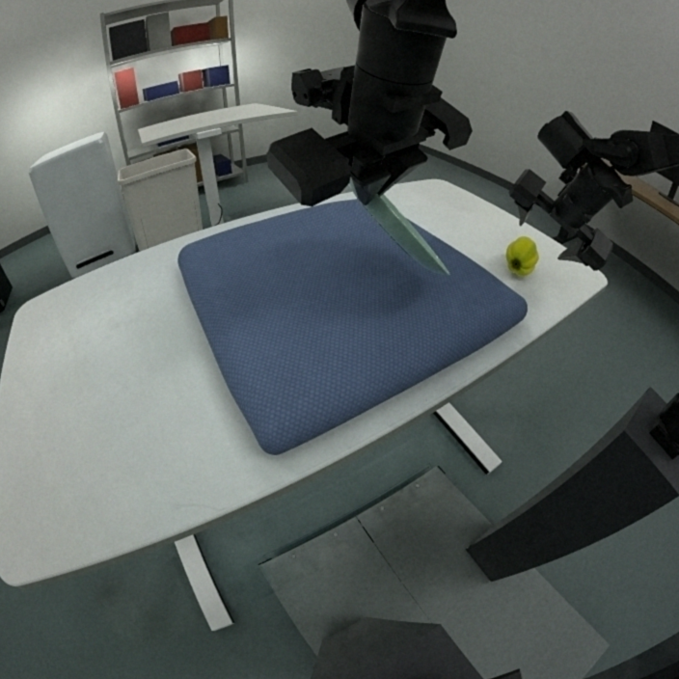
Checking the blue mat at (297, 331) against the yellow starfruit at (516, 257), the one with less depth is the blue mat.
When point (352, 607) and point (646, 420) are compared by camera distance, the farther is point (352, 607).
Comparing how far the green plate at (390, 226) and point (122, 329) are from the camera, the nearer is the green plate at (390, 226).
